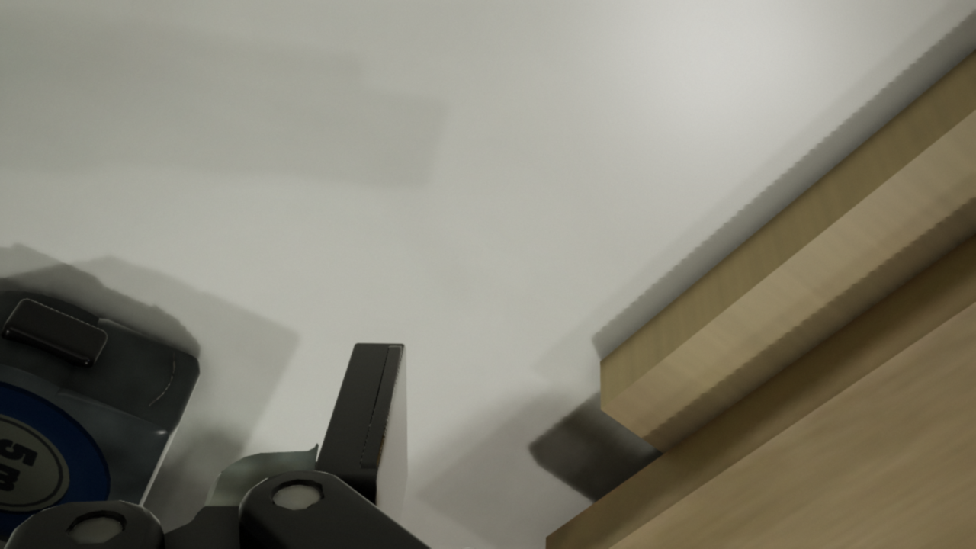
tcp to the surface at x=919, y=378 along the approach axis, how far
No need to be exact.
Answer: 6 cm
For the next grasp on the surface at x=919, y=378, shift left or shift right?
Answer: right
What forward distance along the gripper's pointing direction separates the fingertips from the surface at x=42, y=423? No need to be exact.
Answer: 8 cm
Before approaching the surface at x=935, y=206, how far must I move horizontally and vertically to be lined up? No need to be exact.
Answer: right 6 cm, up 1 cm
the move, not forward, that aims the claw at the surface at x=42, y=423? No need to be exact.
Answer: left 14 cm, down 5 cm
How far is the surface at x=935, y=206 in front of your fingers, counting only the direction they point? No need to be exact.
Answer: 7 cm
